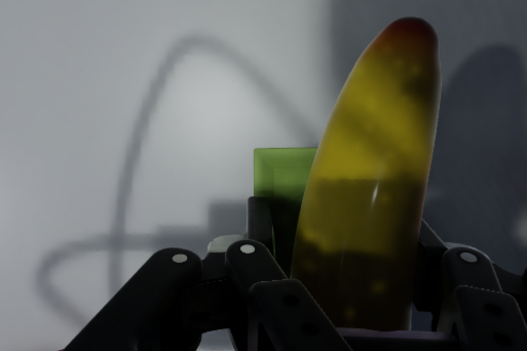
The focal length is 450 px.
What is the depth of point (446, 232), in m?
0.22
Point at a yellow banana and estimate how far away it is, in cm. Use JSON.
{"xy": [360, 242], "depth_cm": 12.5}
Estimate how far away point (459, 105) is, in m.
0.22
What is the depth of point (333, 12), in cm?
22.9
